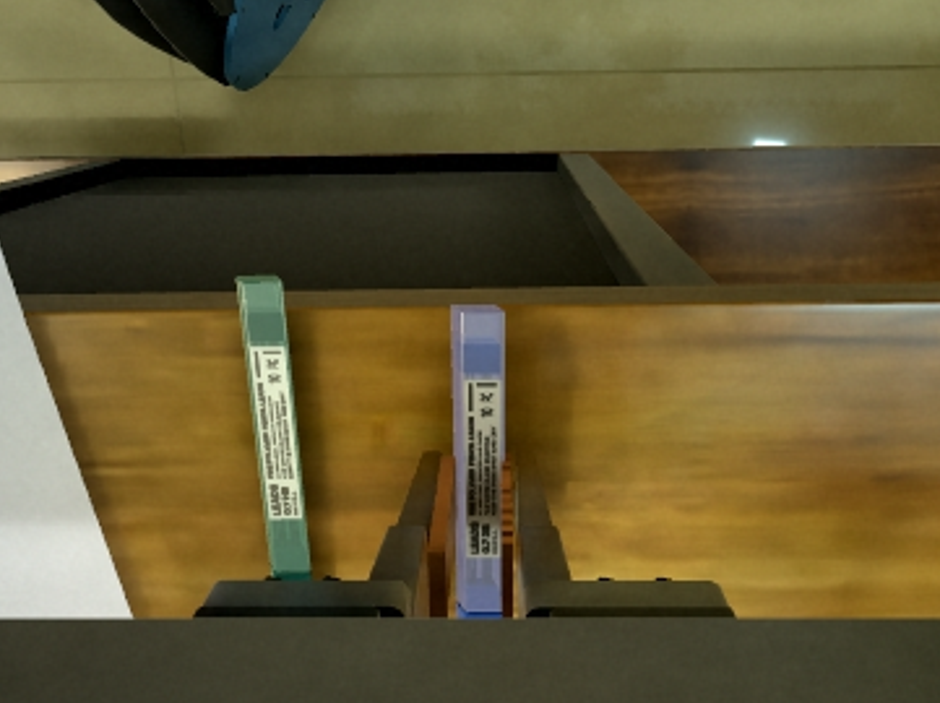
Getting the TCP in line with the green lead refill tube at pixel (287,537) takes 1.7 inches left and 0.7 inches down.
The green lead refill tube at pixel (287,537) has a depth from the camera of 7.7 inches.
